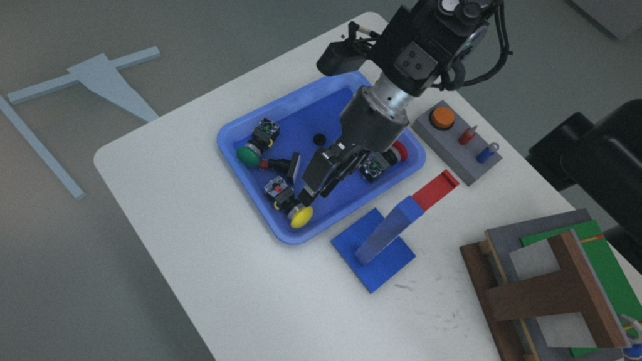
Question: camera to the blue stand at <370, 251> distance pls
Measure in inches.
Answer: Close to 19.2 in.

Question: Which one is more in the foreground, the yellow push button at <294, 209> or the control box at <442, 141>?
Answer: It looks like the yellow push button is nearer.

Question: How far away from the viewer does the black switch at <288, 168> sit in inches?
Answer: Estimated at 23.0 in.

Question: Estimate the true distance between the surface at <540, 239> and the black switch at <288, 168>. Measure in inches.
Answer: I'd say 15.0 in.

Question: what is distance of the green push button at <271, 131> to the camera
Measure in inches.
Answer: I'd say 23.8 in.

